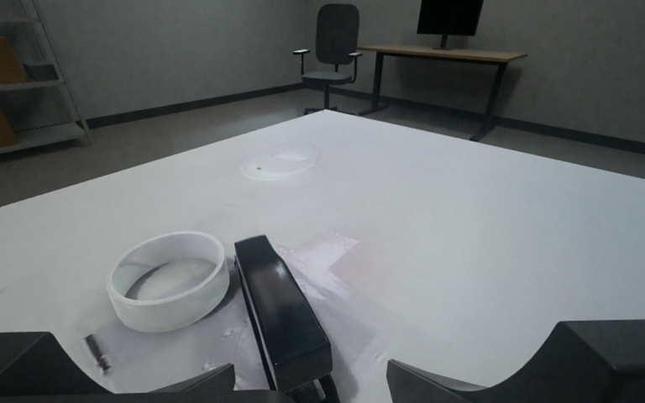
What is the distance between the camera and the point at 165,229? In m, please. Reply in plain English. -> Roughly 0.366 m from the viewpoint.
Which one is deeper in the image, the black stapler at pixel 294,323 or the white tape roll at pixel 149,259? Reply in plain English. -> My answer is the white tape roll.
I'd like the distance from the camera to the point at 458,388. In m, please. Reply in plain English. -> Maybe 0.087 m.
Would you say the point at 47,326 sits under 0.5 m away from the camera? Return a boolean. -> true
